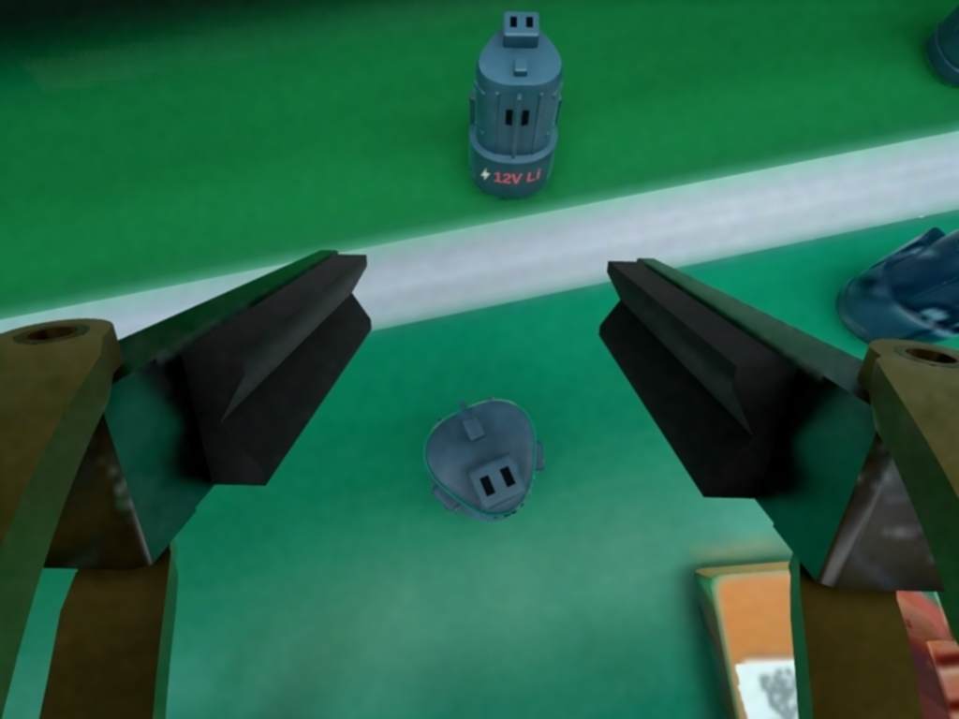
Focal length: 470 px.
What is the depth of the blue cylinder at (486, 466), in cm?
14.7
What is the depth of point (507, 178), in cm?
24.1
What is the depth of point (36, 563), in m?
0.025
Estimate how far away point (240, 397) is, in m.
0.065
